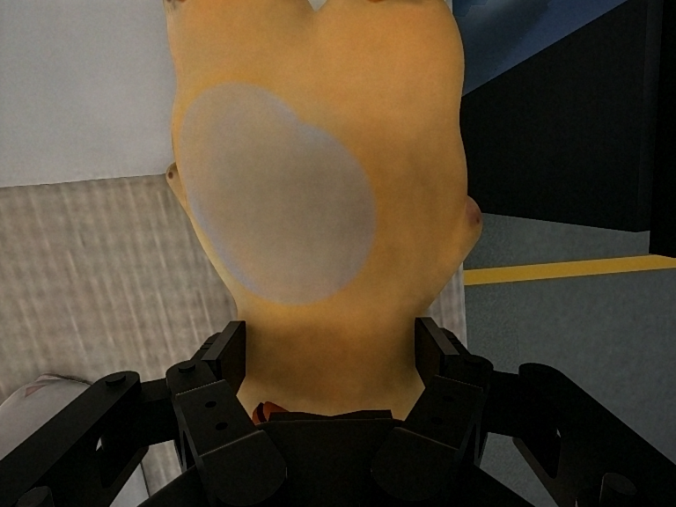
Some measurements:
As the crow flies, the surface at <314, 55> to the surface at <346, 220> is 2.2 inches.
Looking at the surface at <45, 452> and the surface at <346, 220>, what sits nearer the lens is the surface at <45, 452>.
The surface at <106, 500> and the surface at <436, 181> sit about 5.1 inches from each other.
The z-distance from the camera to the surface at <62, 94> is 6.7 inches.
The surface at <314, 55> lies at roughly 4.5 inches from the camera.
